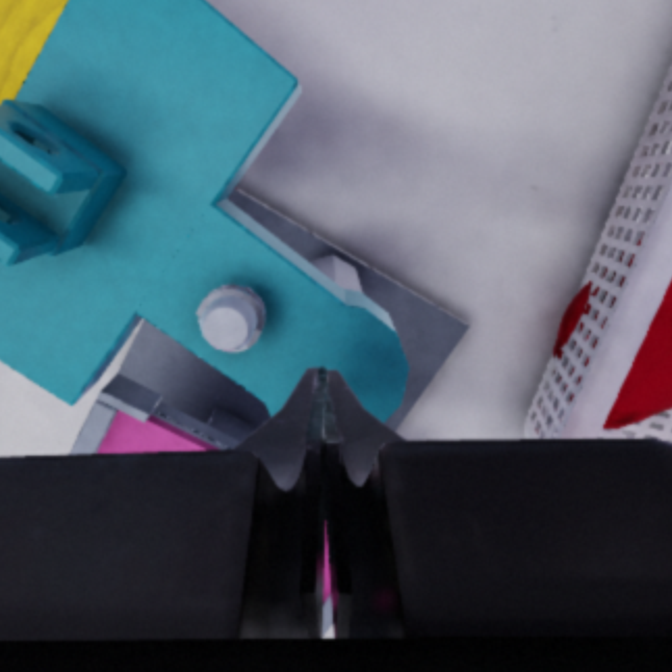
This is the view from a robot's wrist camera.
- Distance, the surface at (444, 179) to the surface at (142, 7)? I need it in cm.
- 18.9 cm
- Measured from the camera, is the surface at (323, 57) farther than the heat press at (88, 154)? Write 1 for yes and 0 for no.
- 1
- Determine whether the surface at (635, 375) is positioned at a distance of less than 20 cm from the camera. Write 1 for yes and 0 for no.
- 0
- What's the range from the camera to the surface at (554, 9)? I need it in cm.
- 26.5 cm
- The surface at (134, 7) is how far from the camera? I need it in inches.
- 5.5 in
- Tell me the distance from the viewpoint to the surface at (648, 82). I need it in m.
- 0.278 m
